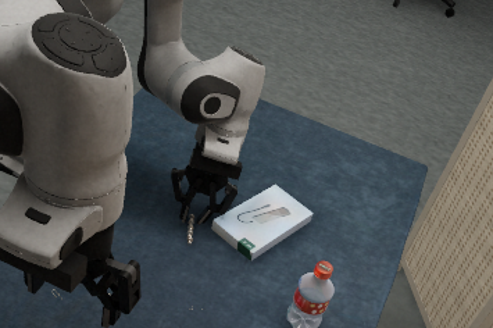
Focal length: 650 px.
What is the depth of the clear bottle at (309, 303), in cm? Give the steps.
True span ≈ 5.8 cm
Endpoints: (293, 297), (324, 310)
Apparent span = √((324 - 293)² + (310 - 297)²) = 34 px
Depth = focal length · true span / apparent span = 650 · 5.8 / 34 = 110.9 cm
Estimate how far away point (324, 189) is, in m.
1.457
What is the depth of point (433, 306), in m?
2.126
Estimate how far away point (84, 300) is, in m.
1.098
